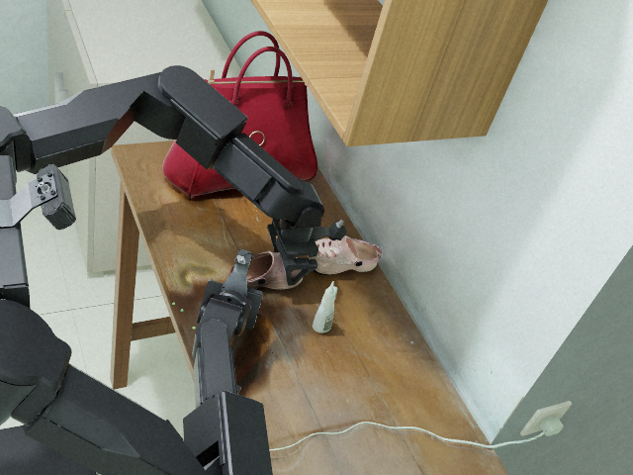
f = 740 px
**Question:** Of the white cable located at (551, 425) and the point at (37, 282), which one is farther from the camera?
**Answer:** the point at (37, 282)

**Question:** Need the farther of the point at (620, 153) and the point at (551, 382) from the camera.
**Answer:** the point at (551, 382)

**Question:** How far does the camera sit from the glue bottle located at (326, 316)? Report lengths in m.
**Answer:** roughly 1.39m

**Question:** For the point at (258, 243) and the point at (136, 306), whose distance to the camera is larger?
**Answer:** the point at (136, 306)

